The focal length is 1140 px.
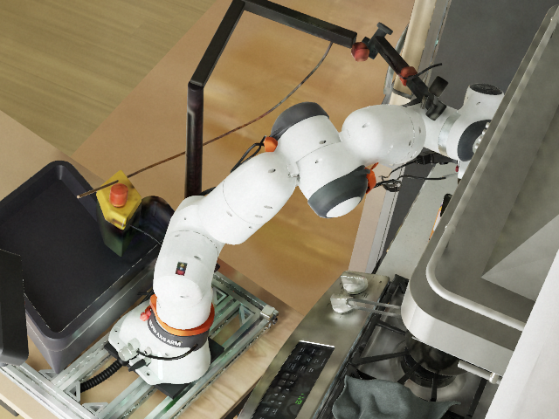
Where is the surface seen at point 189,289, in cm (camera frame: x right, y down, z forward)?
(-16.4, 14.6, 208.4)

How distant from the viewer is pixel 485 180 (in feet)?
5.063

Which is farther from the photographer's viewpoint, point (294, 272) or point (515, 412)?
point (294, 272)

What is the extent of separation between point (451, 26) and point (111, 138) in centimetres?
160.3

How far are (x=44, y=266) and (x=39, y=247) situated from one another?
56 millimetres

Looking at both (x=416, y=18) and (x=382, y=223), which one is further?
(x=382, y=223)

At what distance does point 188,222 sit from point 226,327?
46.7cm

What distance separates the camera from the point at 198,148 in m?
2.539

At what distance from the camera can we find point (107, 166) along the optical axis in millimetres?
3935

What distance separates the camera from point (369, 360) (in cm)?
227.6

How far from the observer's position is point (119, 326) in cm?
244.6

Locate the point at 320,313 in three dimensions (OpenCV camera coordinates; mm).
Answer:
(86, 220, 2405)

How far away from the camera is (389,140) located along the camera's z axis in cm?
202.1

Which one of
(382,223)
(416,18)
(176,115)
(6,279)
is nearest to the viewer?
(6,279)

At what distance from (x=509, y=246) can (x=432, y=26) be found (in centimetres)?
158.4

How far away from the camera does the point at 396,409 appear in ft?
7.049

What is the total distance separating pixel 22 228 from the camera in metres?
2.459
